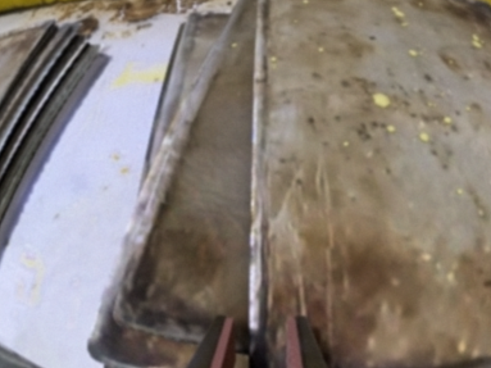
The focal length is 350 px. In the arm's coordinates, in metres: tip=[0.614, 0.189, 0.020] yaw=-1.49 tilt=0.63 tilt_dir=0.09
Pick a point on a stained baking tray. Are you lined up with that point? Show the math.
Stained baking tray: pixel (489, 228)
Going straight down, the gripper lands at: (263, 348)
Error right in the image ≈ 0.135 m
Error up in the image ≈ 0.060 m
Image right, in the arm's axes = (cos(yaw), sin(yaw)) = (cos(-1.49), sin(-1.49)) = (0.081, -0.997)
Image up, in the arm's axes = (-sin(yaw), cos(yaw)) = (0.997, 0.081)
Move = error right × image right + error up × image up = 0.135 × (0.081, -0.997) + 0.060 × (0.997, 0.081) = (0.071, -0.130) m
Goal = tip + move = (0.614, 0.189) + (0.071, -0.130) = (0.685, 0.059) m
Distance to move = √(0.071² + (-0.130)²) = 0.148 m
Lined up (within 0.02 m)? 0.148 ≥ 0.02, so no
